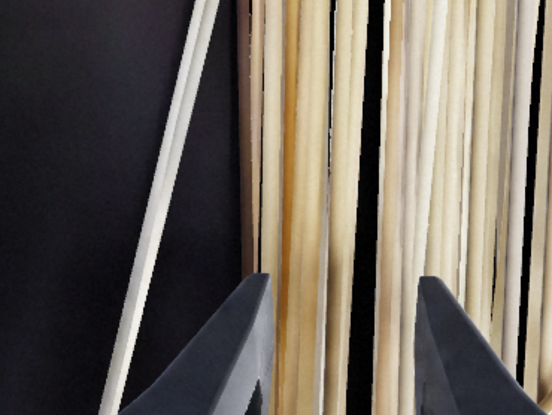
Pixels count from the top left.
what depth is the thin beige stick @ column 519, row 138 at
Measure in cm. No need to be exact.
11
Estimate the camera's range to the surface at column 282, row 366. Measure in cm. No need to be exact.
13
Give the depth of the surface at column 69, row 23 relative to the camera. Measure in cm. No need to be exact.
13
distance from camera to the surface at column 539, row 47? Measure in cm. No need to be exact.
12
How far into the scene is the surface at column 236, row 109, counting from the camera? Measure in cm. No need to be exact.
13
